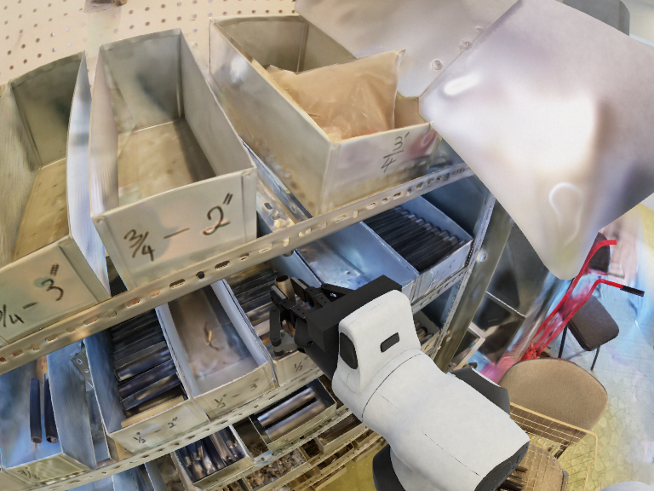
Taking depth into account, the point at (7, 266) and the metal bin located at (151, 107) are 33.4cm apart.
Taking depth into account, the dark pipe located at (36, 424) and the brown chair located at (595, 329) are 228.5cm apart.
Taking depth into account, the point at (583, 335) and the point at (549, 438) are 76.8cm apart.
Taking depth into account, the point at (346, 285) and the point at (96, 241) are 43.3cm apart.
